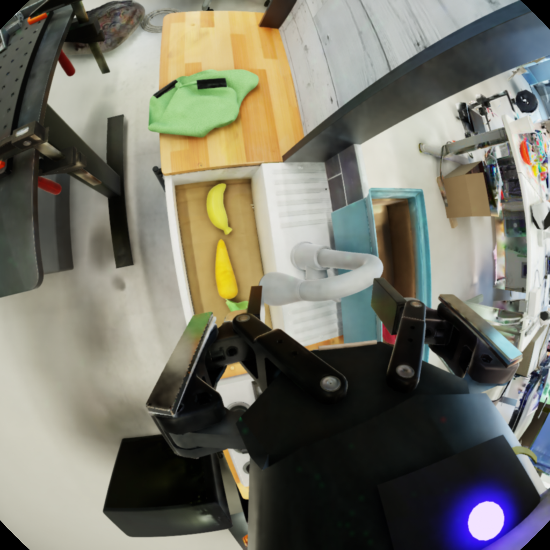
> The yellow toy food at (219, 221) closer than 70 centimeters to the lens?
Yep.
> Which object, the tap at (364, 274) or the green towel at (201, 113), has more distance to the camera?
The green towel.
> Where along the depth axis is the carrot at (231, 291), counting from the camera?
Approximately 44.0 centimeters.
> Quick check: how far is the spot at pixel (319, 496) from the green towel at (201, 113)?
Approximately 43.5 centimeters.
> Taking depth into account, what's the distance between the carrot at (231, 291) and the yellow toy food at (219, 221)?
Approximately 12.8 centimeters.
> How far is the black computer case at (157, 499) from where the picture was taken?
Approximately 55.3 centimeters.
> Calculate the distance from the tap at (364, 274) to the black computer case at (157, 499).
Approximately 95.9 centimeters.
